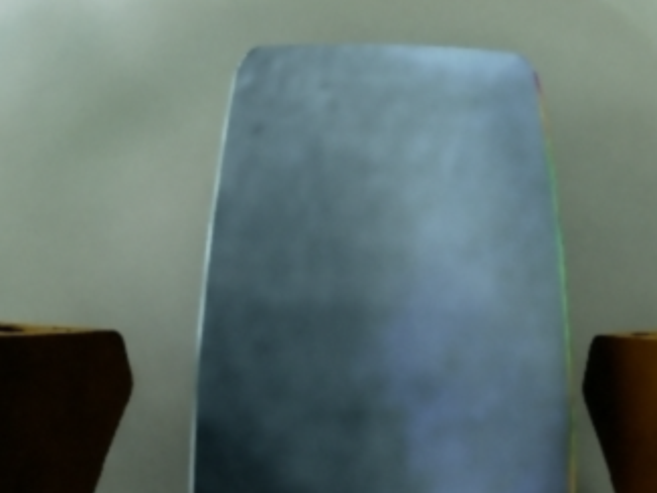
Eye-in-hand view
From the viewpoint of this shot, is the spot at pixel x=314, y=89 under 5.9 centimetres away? nope
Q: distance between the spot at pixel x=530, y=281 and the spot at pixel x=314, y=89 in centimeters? approximately 5.3 centimetres
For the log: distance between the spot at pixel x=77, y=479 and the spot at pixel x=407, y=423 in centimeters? approximately 6.0 centimetres
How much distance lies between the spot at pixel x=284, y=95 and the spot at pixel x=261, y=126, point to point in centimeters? approximately 0.7 centimetres
